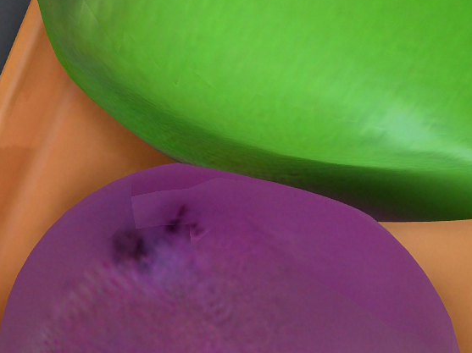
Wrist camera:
How far in front of the end effector tip, along its axis, is pixel (463,221)? -> Approx. 36 mm
Tell me the sideways distance I'd have to cover to line up with pixel (463,221). -> Right by 43 mm
